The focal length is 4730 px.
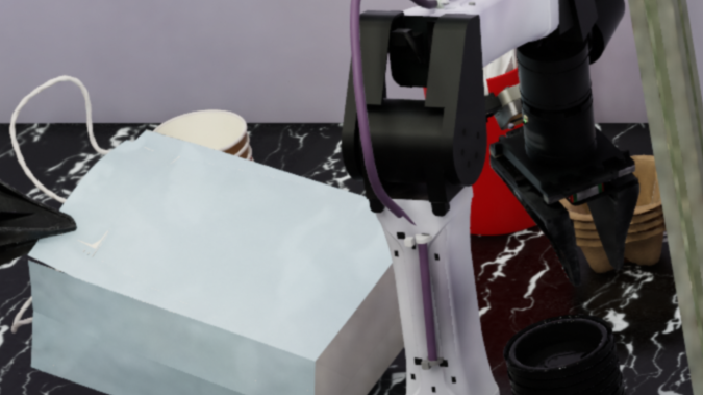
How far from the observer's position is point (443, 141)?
3.465 m

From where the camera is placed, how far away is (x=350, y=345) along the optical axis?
387.4 cm

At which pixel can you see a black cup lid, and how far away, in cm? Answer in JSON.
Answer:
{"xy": [559, 347], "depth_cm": 385.9}

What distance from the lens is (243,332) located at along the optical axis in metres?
3.837

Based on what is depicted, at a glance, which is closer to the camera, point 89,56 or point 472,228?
point 472,228

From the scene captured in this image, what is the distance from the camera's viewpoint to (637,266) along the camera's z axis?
4096 mm

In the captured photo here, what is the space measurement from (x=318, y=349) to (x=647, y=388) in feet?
0.945

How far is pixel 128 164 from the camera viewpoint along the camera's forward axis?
3.980 meters

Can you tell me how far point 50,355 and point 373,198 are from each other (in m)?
0.542

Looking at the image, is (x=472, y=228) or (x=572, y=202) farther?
(x=472, y=228)

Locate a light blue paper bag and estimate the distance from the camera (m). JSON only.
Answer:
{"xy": [254, 312], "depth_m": 3.851}

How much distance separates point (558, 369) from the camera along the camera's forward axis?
149.40 inches

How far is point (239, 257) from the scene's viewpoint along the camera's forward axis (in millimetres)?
3897

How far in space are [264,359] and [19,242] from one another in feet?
0.763

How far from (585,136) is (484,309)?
35.0cm

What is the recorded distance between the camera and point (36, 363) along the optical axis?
3.971m

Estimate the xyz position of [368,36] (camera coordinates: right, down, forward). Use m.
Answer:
(0.012, -0.119, 3.505)

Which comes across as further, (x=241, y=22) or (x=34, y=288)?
(x=241, y=22)

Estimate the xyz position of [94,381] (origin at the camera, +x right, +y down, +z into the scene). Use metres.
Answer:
(-0.215, 0.154, 3.950)
